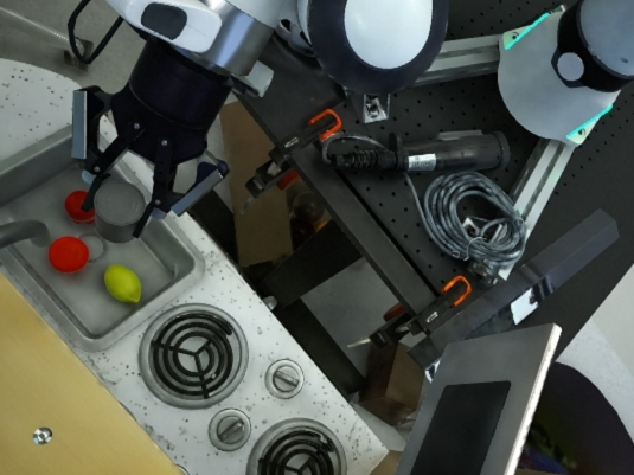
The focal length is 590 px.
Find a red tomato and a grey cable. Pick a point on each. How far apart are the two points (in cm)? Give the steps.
Red tomato: at (77, 254), depth ≈ 74.8 cm
Grey cable: at (498, 251), depth ≈ 73.7 cm
Gap in the image plane ≈ 53.5 cm
Depth gap = 74.8 - 73.7 = 1.1 cm
Total distance = √(gap in the image plane² + depth gap²) = √(53.5² + 1.1²) = 53.5 cm
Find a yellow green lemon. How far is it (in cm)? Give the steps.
Position in the image: (115, 275)
Opposite edges: (104, 274), (140, 292)
Span in pixels = √((140 - 104)² + (292 - 274)²) = 40 px
True span ≈ 5.1 cm
Distance from the camera = focal length × true span / span in pixels = 590 × 5.1 / 40 = 75.2 cm
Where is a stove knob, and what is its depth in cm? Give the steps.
Position in the image: (236, 427)
Opposite edges: (215, 429), (245, 429)
Span in pixels = 245 - 215 = 30 px
True span ≈ 3.7 cm
Distance from the camera = focal length × true span / span in pixels = 590 × 3.7 / 30 = 72.8 cm
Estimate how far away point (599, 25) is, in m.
0.65
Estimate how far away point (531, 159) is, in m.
0.85
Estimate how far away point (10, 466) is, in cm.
30.0
